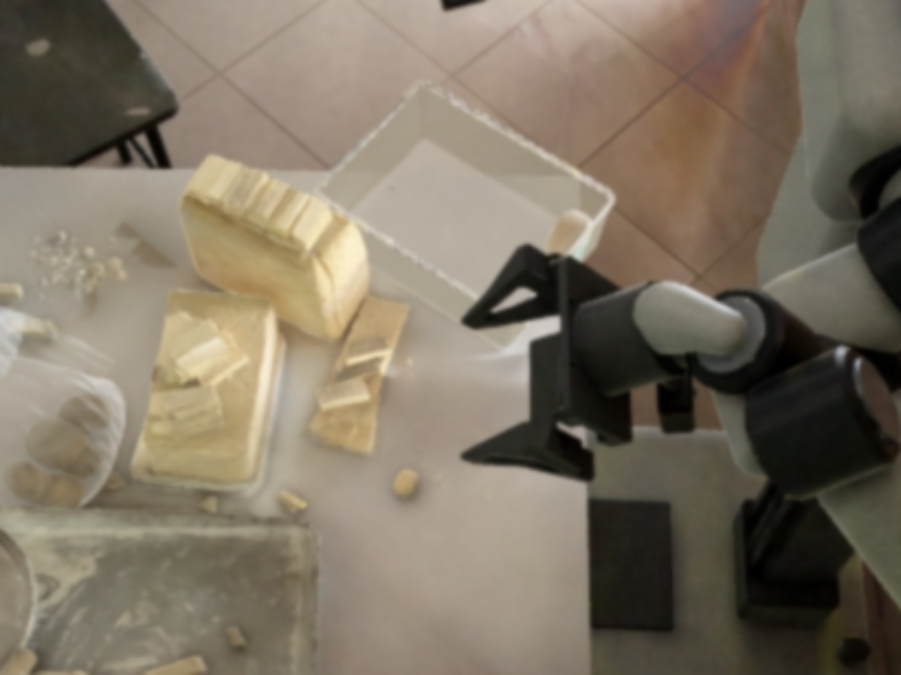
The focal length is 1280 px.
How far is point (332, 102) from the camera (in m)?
2.476
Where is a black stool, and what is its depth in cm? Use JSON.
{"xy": [91, 75], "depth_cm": 192.0}
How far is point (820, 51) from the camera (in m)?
0.907
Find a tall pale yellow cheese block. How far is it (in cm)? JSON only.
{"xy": [326, 308], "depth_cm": 130.5}
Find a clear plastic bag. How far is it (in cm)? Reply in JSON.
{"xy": [40, 432], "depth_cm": 123.5}
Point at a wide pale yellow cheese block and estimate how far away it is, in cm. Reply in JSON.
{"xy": [187, 454], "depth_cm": 124.3}
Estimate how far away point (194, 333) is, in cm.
125.5
